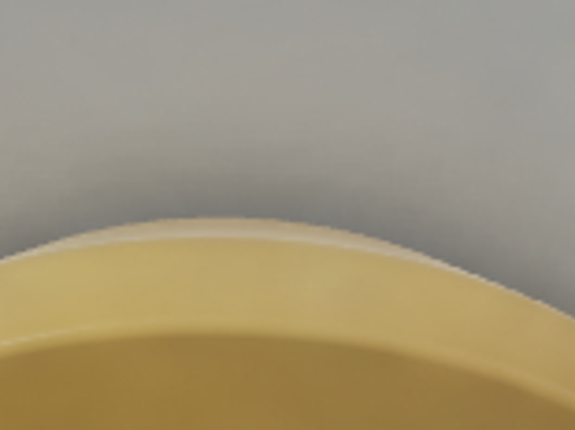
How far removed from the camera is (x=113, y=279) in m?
0.094

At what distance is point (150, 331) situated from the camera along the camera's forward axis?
0.304 ft

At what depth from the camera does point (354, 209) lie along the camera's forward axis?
0.114 metres

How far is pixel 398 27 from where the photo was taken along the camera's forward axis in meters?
0.106

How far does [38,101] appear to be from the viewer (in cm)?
10.9

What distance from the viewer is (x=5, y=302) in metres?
0.095

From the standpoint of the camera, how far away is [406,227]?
115 millimetres

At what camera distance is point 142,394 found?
9.5 cm

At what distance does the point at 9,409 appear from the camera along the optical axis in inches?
3.77
